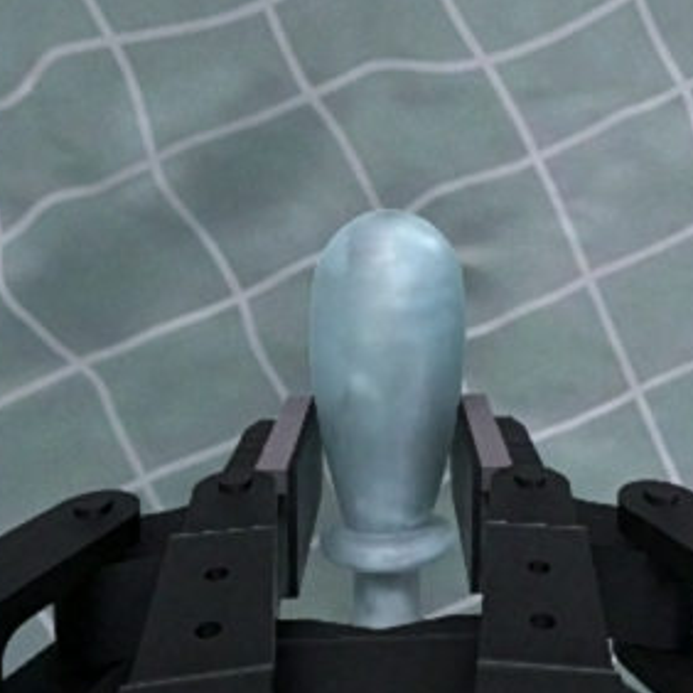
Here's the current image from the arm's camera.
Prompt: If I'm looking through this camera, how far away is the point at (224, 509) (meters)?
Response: 0.109

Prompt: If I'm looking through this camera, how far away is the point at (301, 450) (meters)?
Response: 0.128

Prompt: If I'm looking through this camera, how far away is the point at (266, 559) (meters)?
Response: 0.087

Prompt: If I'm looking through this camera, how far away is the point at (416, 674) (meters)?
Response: 0.077

